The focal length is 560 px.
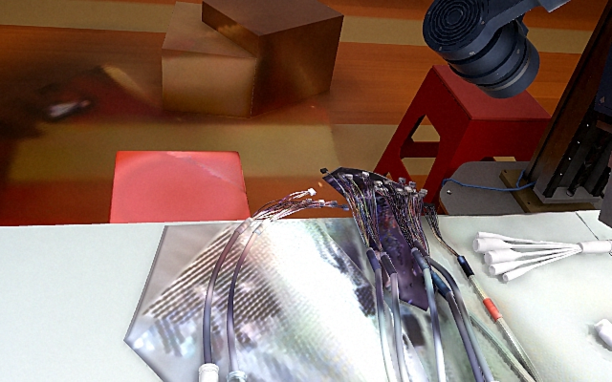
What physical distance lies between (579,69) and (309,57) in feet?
3.920

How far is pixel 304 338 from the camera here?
49.4 centimetres

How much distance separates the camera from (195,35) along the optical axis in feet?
6.641

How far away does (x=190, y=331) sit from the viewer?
1.588 feet

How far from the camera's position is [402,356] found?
0.490 metres

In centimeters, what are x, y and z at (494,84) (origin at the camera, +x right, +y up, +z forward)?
(20.8, 11.7, 62.0)

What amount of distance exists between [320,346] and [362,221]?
0.558ft

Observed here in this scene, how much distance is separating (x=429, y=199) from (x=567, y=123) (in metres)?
0.474

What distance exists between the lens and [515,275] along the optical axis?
58.9cm

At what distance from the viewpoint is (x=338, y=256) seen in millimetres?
581

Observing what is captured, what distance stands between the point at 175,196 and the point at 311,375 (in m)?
0.604

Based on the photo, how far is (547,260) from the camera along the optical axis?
0.617 m

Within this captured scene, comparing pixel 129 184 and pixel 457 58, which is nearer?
pixel 457 58

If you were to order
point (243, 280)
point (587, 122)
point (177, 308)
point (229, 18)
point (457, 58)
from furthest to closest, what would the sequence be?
point (229, 18), point (587, 122), point (457, 58), point (243, 280), point (177, 308)

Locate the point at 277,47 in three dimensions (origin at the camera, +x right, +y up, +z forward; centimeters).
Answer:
(-10.1, 51.3, 200.9)

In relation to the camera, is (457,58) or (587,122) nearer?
(457,58)

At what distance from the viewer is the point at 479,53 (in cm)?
57.0
